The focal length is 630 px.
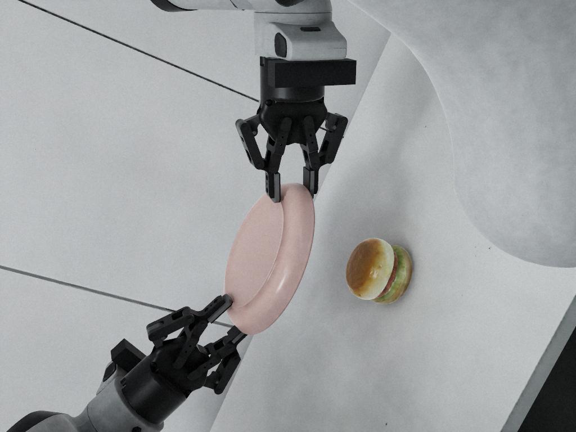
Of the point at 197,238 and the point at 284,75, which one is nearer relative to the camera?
the point at 284,75

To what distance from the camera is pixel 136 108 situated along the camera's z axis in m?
1.00

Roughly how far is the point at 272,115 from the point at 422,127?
11.51 inches

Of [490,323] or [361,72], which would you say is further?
[361,72]

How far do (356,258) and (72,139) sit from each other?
19.00 inches

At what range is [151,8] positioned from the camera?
963mm

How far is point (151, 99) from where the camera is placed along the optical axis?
100.2 cm

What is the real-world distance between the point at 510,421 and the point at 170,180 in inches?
25.59

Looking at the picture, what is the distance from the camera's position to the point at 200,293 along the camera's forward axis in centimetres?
113.5

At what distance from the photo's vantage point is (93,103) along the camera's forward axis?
0.98 m

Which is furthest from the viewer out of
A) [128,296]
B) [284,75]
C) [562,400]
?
[562,400]

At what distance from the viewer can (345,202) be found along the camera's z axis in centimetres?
105.0

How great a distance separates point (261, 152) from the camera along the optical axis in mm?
1089

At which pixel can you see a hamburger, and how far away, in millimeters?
(373,276), 811 millimeters

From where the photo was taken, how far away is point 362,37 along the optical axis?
3.575 feet

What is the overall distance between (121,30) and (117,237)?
1.100 ft

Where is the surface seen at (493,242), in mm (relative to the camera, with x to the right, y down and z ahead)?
(113, 15, 344)

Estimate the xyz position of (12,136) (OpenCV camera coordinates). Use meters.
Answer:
(-0.418, -0.121, 0.952)

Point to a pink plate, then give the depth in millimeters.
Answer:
(267, 237), 763 millimeters
